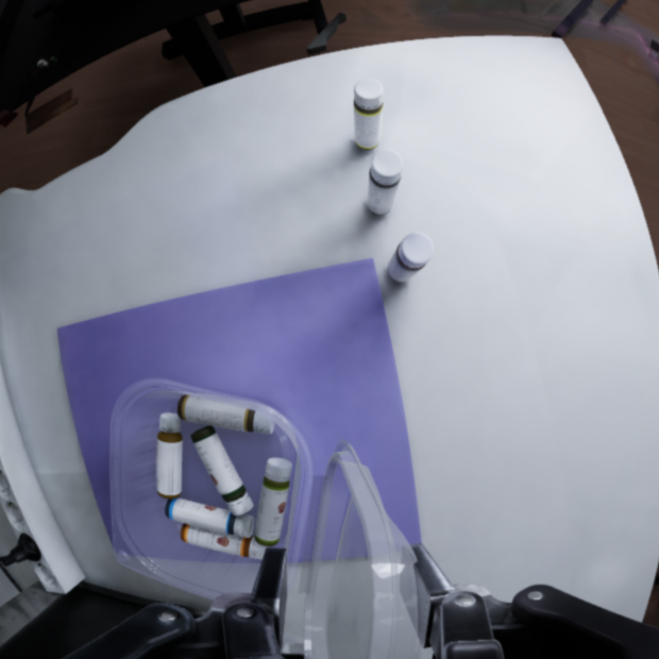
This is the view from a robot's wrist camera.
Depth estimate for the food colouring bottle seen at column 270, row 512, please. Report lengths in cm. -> Close to 27.2 cm.
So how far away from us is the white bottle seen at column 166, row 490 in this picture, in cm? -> Approximately 27.8 cm.
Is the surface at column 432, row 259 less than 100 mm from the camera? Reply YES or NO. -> NO
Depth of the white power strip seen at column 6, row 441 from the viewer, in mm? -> Depth: 298 mm.
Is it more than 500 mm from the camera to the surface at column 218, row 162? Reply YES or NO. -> NO
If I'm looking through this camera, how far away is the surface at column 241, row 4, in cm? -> That's 101.9 cm.
